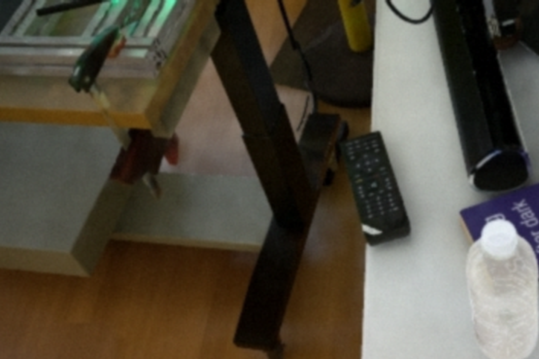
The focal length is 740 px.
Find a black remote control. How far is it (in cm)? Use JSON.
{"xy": [384, 192], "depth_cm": 88.0}
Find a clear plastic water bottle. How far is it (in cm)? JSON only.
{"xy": [498, 329], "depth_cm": 68.7}
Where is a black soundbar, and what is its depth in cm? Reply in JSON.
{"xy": [480, 127], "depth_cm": 84.9}
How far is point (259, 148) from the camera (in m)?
1.368
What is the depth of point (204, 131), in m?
1.973
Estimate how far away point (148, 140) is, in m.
1.020
